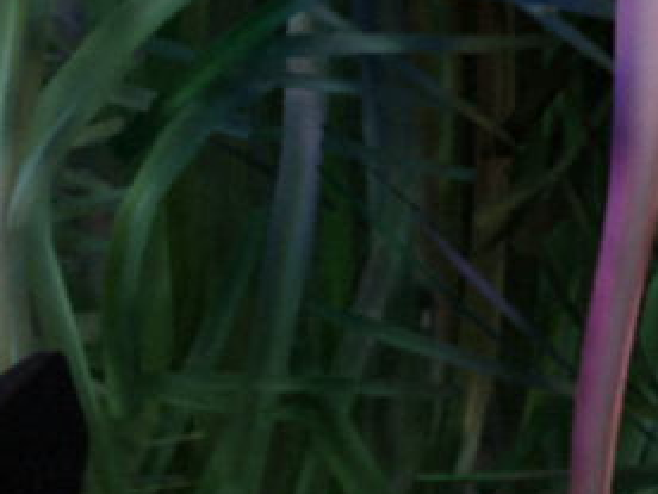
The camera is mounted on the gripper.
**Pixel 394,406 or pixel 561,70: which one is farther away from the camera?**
pixel 394,406

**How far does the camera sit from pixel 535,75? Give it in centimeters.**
17.0

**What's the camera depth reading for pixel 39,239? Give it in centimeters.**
18.3

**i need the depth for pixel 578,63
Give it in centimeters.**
16.0

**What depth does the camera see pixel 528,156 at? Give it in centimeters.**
17.5

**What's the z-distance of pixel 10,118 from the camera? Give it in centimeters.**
17.8

